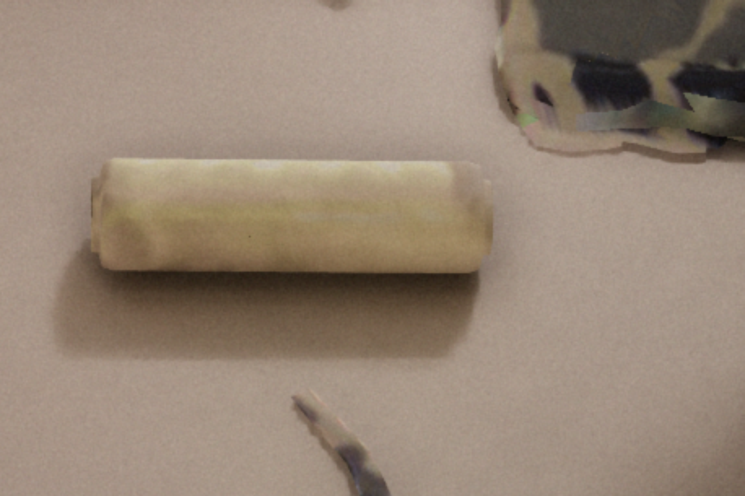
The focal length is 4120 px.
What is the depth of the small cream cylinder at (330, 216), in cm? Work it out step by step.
Actual size ~ 5.8 cm
Edge pixels: (91, 214), (492, 218)
Size in the image = sqrt((492 - 91)**2 + (218 - 214)**2) = 401 px
Distance = focal length * actual size / size in the image = 4120 * 5.8 / 401 = 59.6 cm
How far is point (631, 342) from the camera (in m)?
0.599
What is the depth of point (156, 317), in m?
0.597
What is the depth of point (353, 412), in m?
0.588
